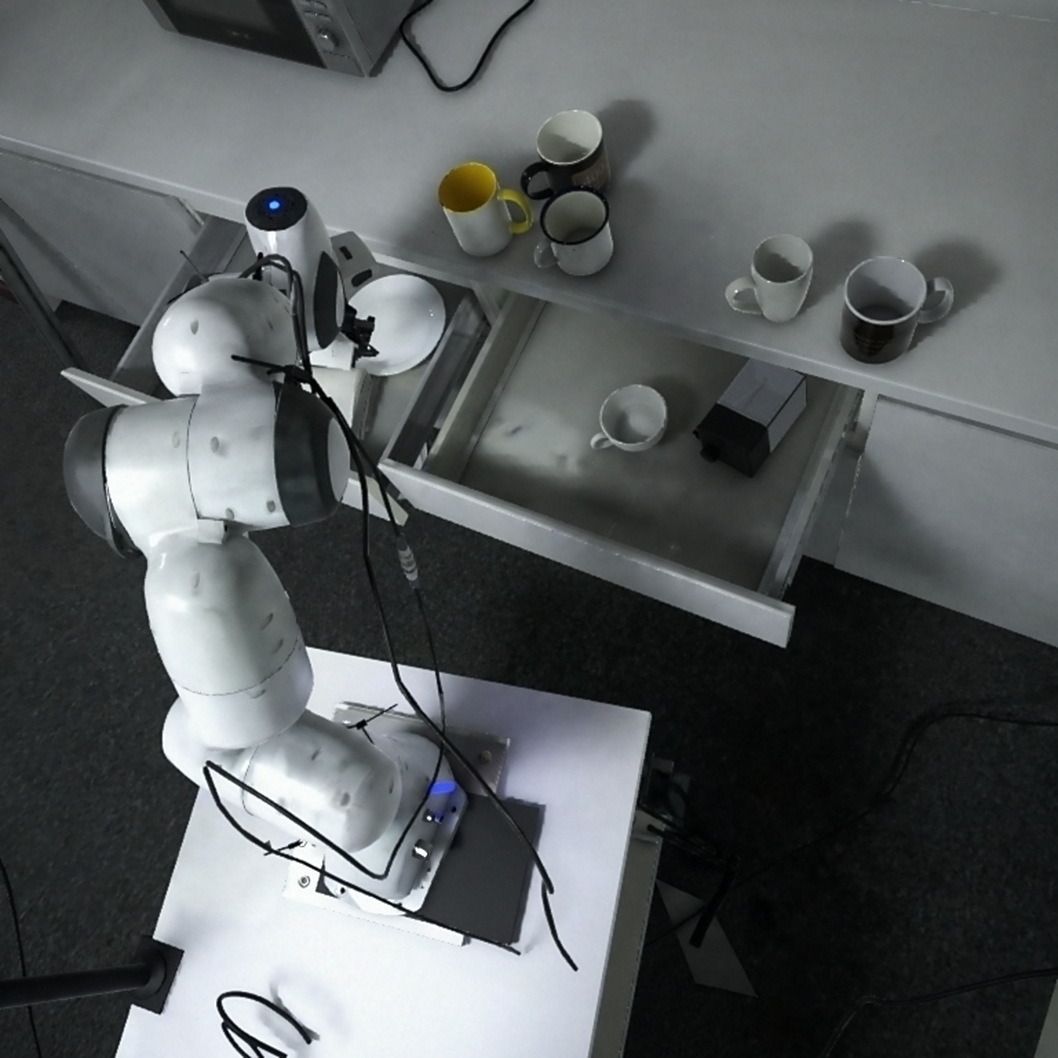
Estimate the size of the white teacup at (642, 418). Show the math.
Real span ≈ 9.7 cm
Opposite edges: (600, 415), (666, 420)
Span in pixels = sqrt((666 - 600)^2 + (420 - 415)^2) = 66 px
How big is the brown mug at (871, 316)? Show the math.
Real span ≈ 12.3 cm
Opposite edges: (841, 345), (920, 271)
Span in pixels = sqrt((920 - 841)^2 + (345 - 271)^2) = 108 px
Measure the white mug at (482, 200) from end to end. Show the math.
Real span ≈ 11.9 cm
Opposite edges: (464, 163), (505, 245)
Span in pixels = sqrt((505 - 464)^2 + (245 - 163)^2) = 92 px
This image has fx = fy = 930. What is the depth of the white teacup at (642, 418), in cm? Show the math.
Depth = focal length * real span / span in pixels = 930 * 9.7 / 66 = 136.7 cm
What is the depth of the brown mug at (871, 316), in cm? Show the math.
Depth = focal length * real span / span in pixels = 930 * 12.3 / 108 = 105.9 cm
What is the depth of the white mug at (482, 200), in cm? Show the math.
Depth = focal length * real span / span in pixels = 930 * 11.9 / 92 = 120.3 cm
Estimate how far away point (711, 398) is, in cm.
139.0
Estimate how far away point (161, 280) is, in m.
1.990
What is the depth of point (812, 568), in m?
1.966
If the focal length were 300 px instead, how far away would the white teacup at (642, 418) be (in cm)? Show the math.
Depth = focal length * real span / span in pixels = 300 * 9.7 / 66 = 44.1 cm
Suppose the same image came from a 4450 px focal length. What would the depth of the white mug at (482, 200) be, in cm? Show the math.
Depth = focal length * real span / span in pixels = 4450 * 11.9 / 92 = 575.6 cm
